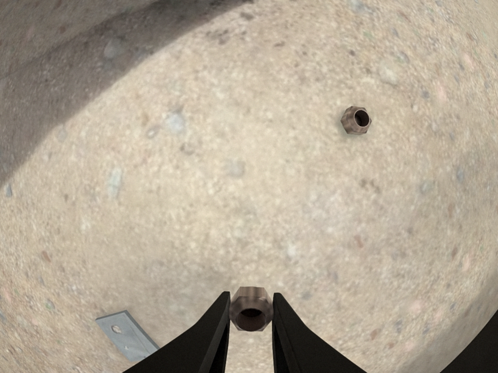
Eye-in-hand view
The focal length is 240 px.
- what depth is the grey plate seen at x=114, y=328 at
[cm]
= 16.3
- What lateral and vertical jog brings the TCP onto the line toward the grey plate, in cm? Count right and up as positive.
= -12.2, -8.9
